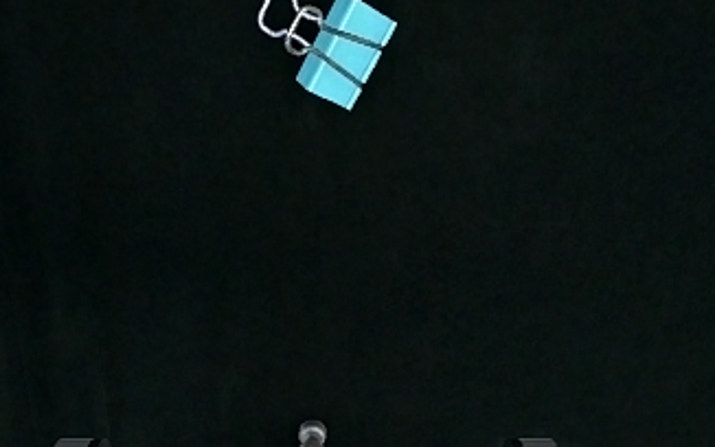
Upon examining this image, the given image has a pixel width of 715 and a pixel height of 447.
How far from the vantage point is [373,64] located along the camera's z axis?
0.832 ft

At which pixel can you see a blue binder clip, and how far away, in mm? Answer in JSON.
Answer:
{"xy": [332, 64], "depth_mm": 241}

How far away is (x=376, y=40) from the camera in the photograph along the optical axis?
9.91 inches

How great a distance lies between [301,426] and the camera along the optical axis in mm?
292

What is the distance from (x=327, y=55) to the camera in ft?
0.793
